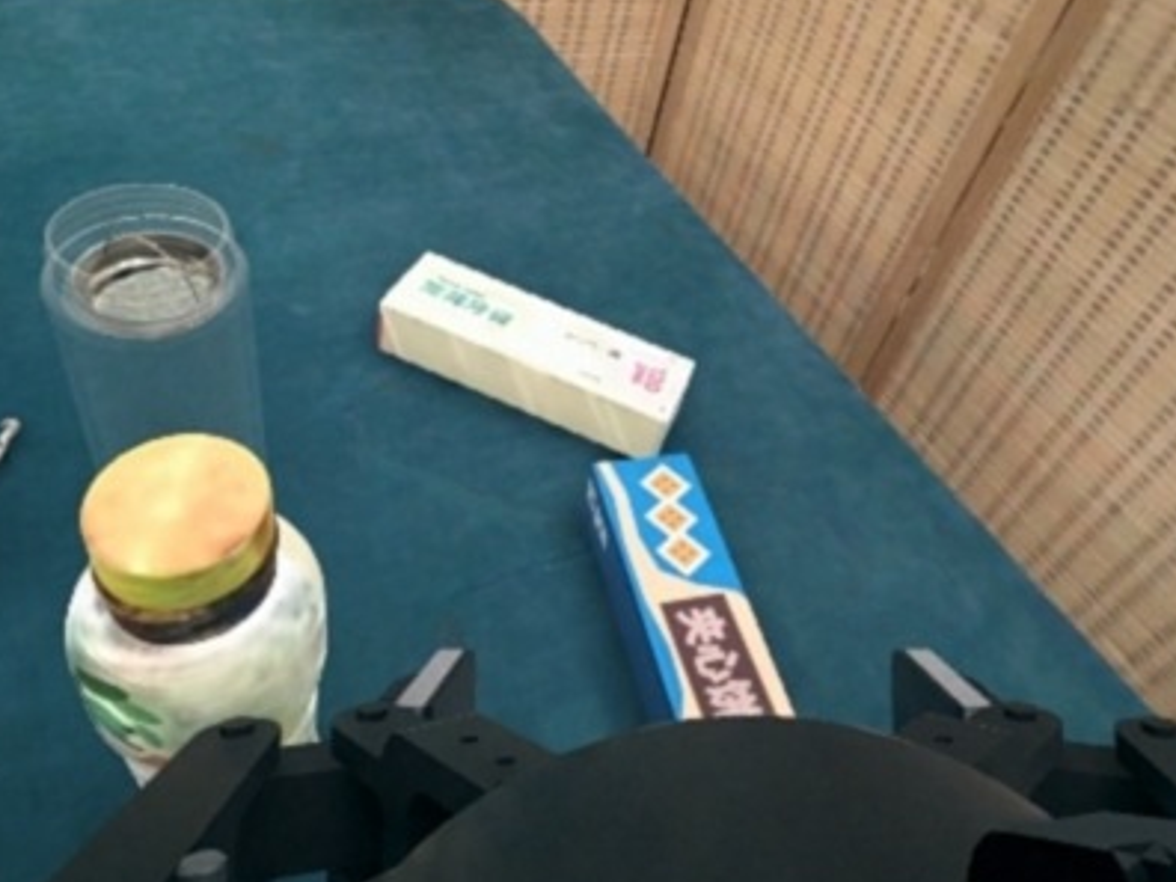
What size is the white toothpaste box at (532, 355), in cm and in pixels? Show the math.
True span ≈ 18.9 cm
Opposite edges: (387, 294), (676, 415)
Span in the image = √((676 − 387)² + (415 − 294)²) = 313 px
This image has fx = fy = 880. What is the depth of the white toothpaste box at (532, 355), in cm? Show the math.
Depth = focal length × true span / span in the image = 880 × 18.9 / 313 = 53.1 cm
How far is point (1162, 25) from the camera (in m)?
0.717
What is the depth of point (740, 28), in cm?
112.8
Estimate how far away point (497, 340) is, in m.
0.525
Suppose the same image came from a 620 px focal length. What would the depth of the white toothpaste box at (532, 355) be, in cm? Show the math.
Depth = focal length × true span / span in the image = 620 × 18.9 / 313 = 37.4 cm
